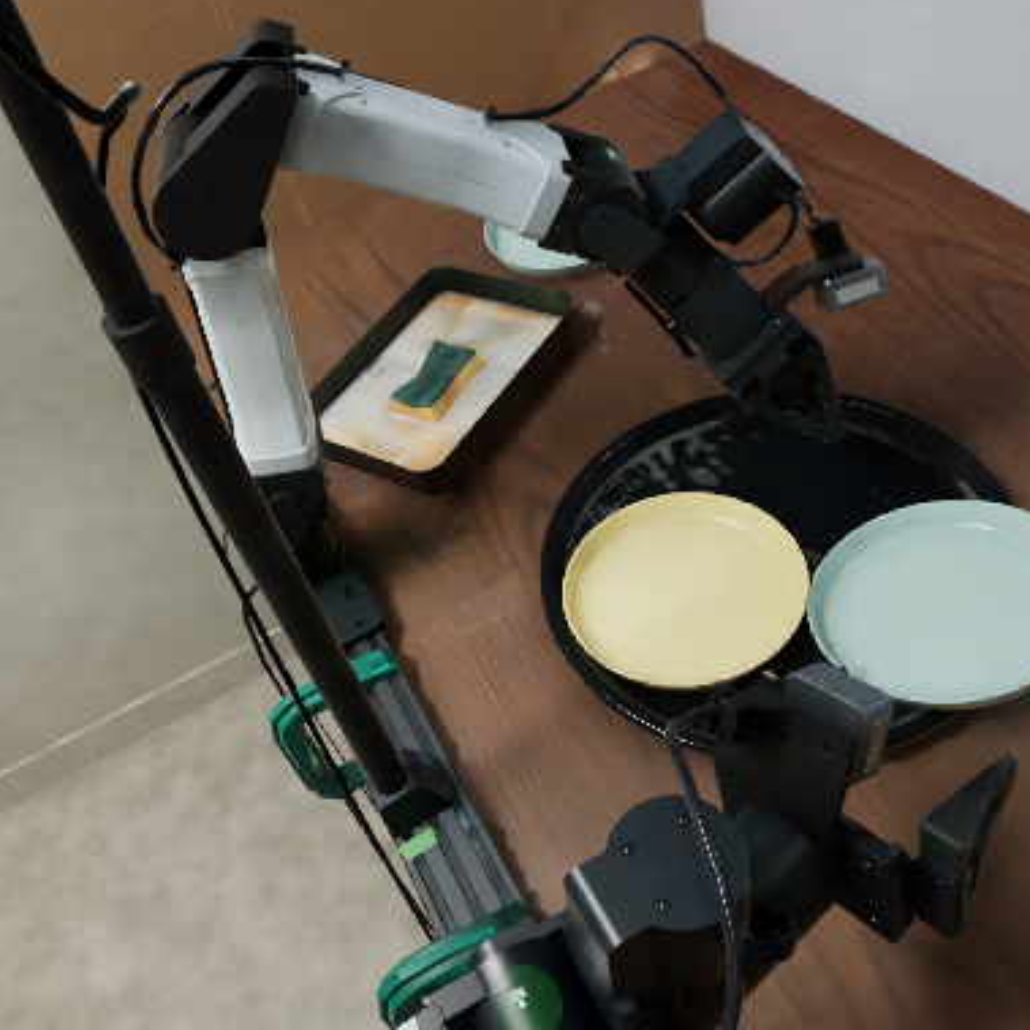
Measure the width of the yellow plate at (710,580) from the image.
Answer:
Roughly 7.3 inches.
How far apart are the yellow plate at (710,580) and the mint green plate at (930,637) in real space, point to point?
Answer:
approx 6.5 inches
What's the depth to the mint green plate at (930,637)?
Answer:
Its depth is about 30.5 inches.
Check which of the yellow plate at (710,580) and the rectangular baking tray at (523,324) is farther from the camera.
Answer:
It would be the rectangular baking tray.
